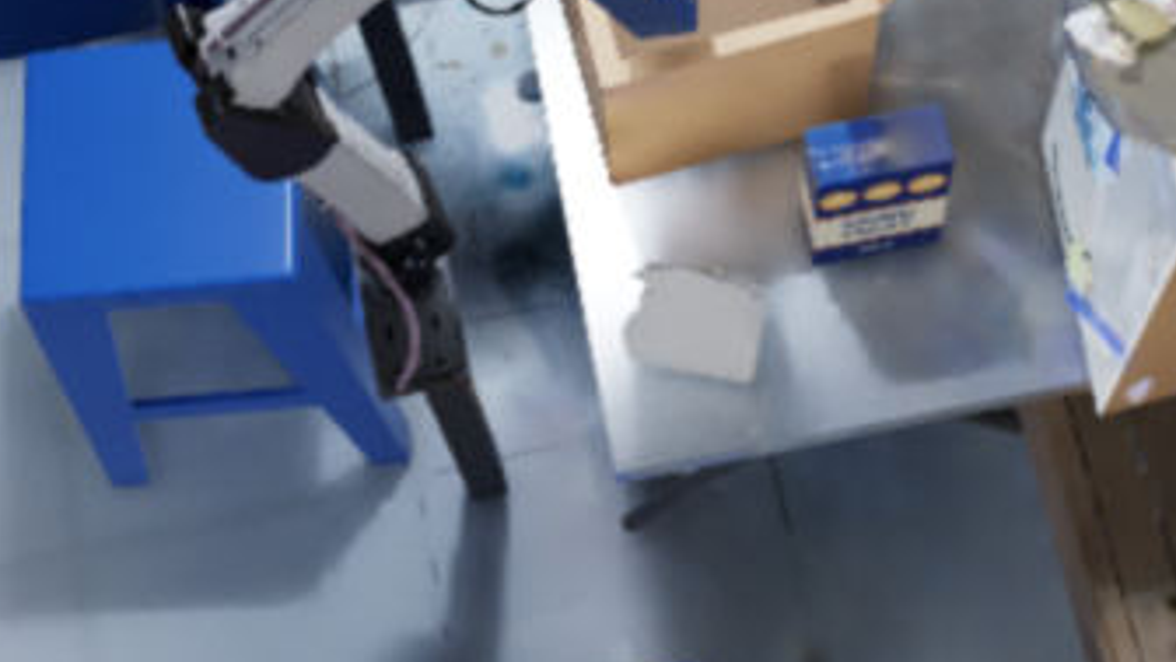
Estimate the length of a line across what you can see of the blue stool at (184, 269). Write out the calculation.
Real size ~ 29.0 cm
Endpoints: (30, 325), (307, 226)
Size in pixels = sqrt((307 - 30)**2 + (325 - 226)**2) = 294 px
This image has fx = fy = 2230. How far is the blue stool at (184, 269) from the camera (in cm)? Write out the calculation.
Depth = focal length * real size / size in pixels = 2230 * 29.0 / 294 = 220.0 cm
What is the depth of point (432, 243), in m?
1.79
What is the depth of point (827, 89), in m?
1.86
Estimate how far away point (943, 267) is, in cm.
189.0
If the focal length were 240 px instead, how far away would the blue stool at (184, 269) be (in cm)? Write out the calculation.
Depth = focal length * real size / size in pixels = 240 * 29.0 / 294 = 23.7 cm
